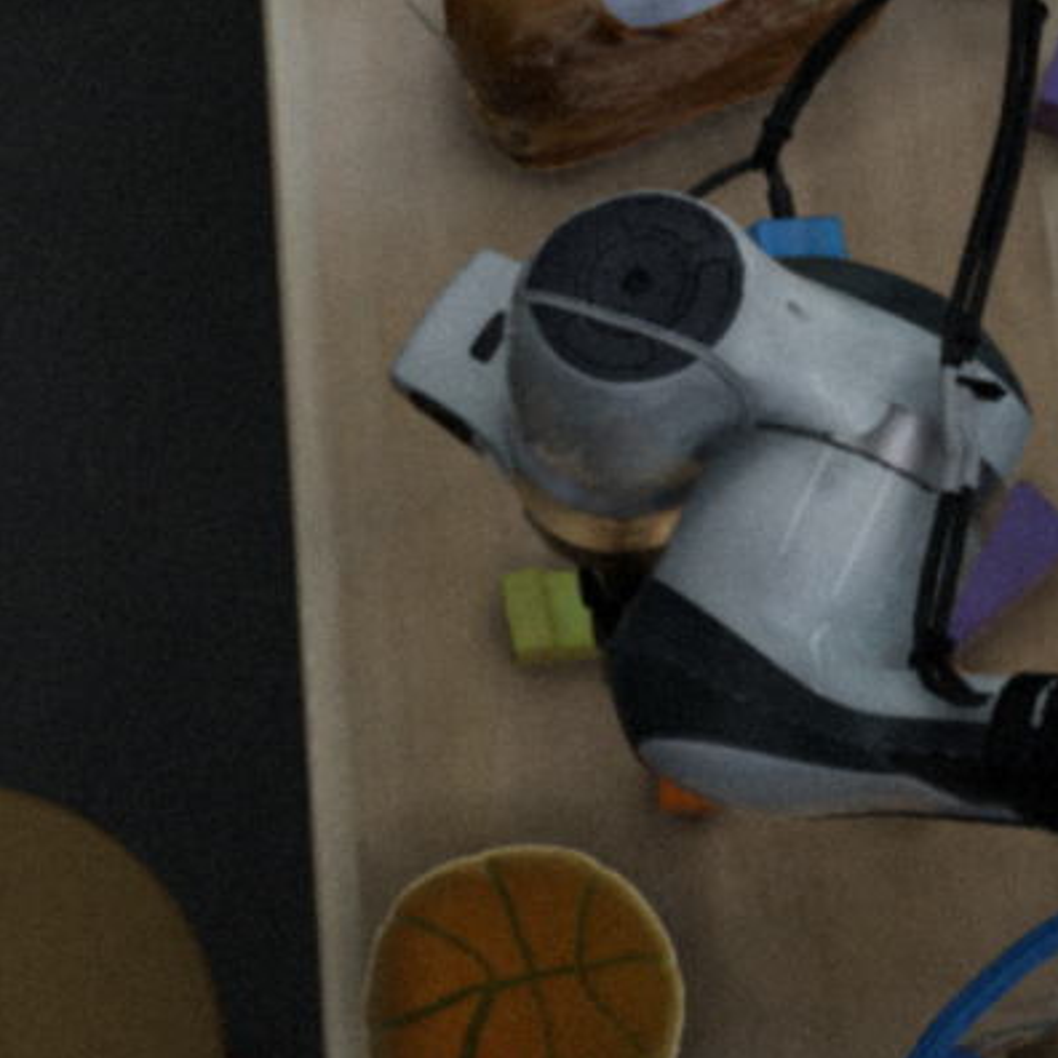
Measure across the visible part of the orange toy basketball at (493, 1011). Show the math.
Physical span: about 13.6 cm
Edge pixels: (364, 1011), (683, 1011)
Span in pixels = 683 - 364 = 319 px
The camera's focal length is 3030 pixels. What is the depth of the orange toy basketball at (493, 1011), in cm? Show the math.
Distance from the camera = focal length * physical span / span in pixels = 3030 * 13.6 / 319 = 129.2 cm
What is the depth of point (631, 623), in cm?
100.9
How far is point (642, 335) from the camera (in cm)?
97.8
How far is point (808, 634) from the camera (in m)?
0.97
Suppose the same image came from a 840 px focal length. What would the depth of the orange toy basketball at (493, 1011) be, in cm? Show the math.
Distance from the camera = focal length * physical span / span in pixels = 840 * 13.6 / 319 = 35.8 cm
